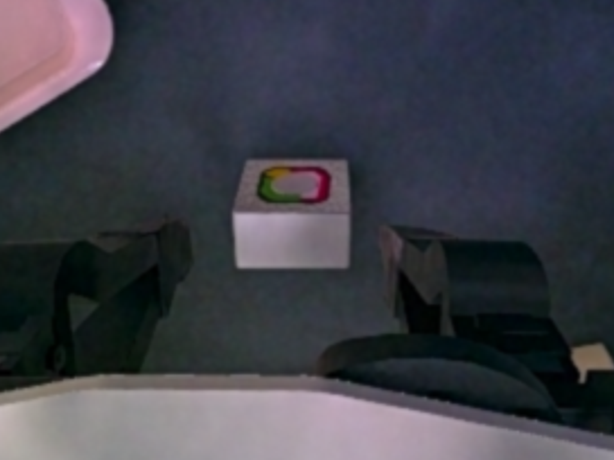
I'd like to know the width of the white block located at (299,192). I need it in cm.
Width-wise, the white block located at (299,192) comes in at 3.6 cm.

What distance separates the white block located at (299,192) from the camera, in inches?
In camera coordinates, the white block located at (299,192) has a depth of 7.7 in.

